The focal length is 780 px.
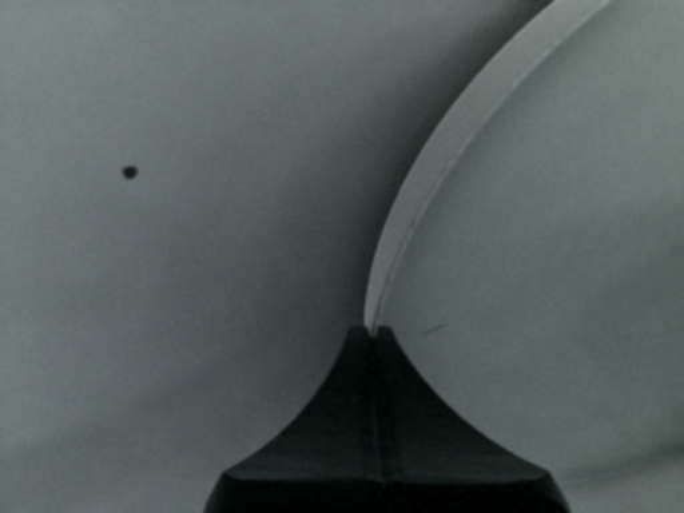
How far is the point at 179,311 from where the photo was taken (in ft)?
0.58

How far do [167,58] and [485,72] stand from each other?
0.195 ft

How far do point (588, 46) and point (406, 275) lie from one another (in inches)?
2.43

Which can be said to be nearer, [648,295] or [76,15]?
[76,15]

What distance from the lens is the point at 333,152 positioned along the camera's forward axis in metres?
0.17

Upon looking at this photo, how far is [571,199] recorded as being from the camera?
0.587ft

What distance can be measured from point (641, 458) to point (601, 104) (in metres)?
0.14

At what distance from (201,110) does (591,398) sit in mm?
141

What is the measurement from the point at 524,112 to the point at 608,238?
47 millimetres

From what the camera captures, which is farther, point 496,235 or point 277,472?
point 496,235

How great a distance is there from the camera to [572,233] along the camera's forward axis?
185 mm

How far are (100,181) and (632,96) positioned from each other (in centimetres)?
11.2

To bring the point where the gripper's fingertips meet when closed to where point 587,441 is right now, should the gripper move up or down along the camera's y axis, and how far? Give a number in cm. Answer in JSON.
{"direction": "down", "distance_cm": 3.3}

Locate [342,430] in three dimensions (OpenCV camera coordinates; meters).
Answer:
(0.000, 0.027, 0.121)

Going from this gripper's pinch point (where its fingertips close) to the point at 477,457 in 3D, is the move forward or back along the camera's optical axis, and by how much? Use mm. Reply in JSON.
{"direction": "back", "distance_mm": 58}

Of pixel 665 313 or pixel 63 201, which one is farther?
pixel 665 313

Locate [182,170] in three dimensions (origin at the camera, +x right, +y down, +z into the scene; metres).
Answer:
(-0.032, -0.017, 0.158)

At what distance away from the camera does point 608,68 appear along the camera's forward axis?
16.2cm

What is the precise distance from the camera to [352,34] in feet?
0.51

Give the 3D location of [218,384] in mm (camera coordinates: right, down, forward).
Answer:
(-30, 31, 191)

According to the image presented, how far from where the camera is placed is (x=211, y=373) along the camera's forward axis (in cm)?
18.9

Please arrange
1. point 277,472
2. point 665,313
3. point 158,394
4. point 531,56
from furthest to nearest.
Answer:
point 665,313, point 158,394, point 531,56, point 277,472

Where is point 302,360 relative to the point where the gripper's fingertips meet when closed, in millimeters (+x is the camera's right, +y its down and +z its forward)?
(-16, 3, 27)

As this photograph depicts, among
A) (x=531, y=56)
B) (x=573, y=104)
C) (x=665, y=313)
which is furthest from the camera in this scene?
(x=665, y=313)

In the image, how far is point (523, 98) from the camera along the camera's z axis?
0.16 metres

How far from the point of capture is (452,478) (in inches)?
3.97

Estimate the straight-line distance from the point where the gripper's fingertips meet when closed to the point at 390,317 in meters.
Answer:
0.02
